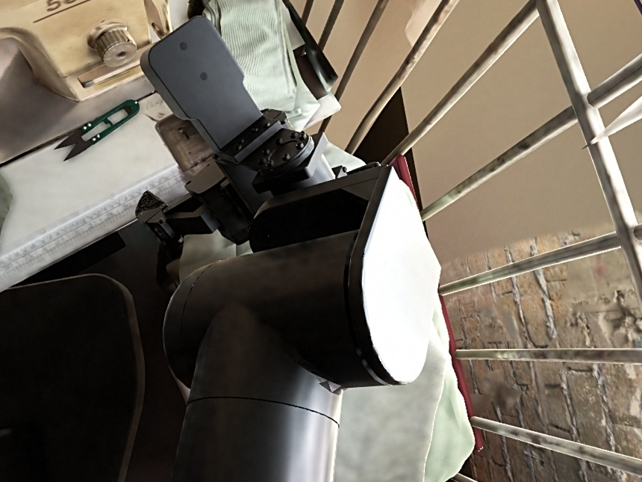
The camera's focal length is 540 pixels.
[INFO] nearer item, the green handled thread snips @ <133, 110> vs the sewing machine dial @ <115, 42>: the sewing machine dial
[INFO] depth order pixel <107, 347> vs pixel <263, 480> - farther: pixel <107, 347>
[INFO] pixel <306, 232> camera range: 31.1 cm
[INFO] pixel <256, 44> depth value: 75.3 cm
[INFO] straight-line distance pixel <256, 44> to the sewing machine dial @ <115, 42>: 18.7 cm
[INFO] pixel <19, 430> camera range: 102.9 cm
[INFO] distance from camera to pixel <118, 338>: 117.3 cm
